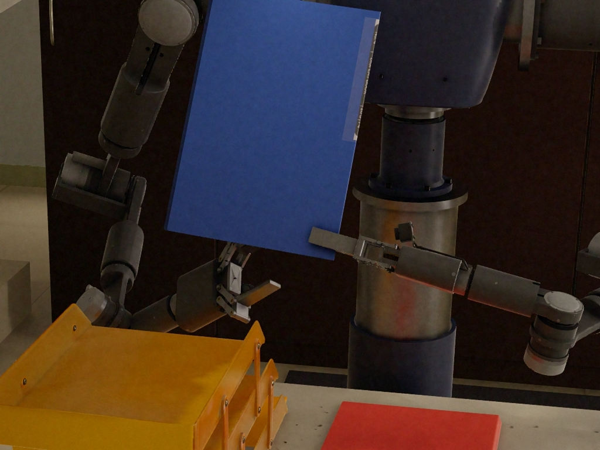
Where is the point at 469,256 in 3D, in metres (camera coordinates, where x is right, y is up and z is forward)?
(0.485, -0.090, 3.671)

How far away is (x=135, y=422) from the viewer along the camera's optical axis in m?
1.412

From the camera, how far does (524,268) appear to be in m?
3.657

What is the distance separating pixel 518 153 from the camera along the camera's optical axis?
3.559m

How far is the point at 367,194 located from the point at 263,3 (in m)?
0.382

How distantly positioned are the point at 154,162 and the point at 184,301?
6.183 ft

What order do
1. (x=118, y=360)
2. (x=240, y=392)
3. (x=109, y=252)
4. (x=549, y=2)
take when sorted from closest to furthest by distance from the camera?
(x=118, y=360)
(x=240, y=392)
(x=549, y=2)
(x=109, y=252)

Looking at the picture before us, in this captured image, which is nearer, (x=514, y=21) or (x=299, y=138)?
(x=299, y=138)

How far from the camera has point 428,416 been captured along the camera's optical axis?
1.928 meters

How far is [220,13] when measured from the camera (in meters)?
1.814

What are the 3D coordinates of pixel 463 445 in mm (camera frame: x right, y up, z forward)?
(234, -316, 1840)

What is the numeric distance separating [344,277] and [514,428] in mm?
1845

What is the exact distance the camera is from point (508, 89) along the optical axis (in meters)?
3.510

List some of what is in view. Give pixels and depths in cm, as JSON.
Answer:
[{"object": "blue folder", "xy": [279, 81], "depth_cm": 178.8}]

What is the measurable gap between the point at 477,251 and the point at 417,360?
1.616 metres

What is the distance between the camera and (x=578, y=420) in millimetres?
1947

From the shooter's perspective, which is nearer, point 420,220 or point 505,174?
point 420,220

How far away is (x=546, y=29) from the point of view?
1.927 m
